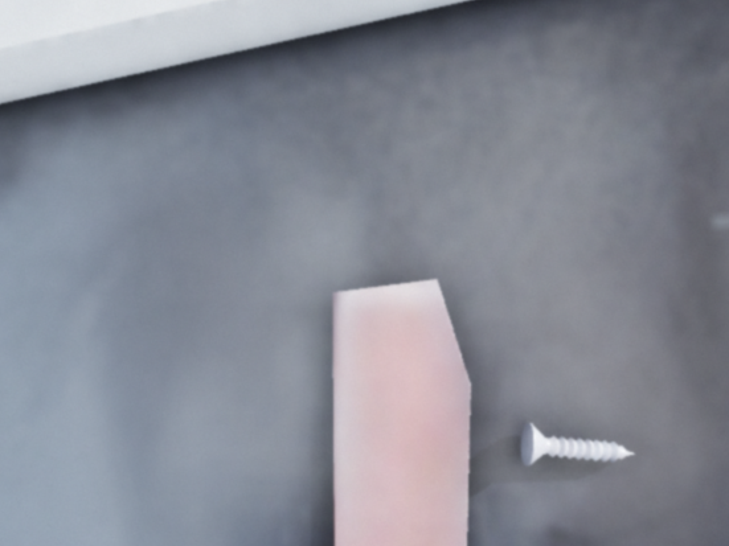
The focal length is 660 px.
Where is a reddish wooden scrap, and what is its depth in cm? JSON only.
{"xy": [385, 455], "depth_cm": 12.0}
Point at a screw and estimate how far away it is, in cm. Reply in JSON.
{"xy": [532, 452], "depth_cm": 11.5}
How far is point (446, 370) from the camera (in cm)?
12.1
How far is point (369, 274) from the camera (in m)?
0.126
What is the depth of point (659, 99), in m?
0.127
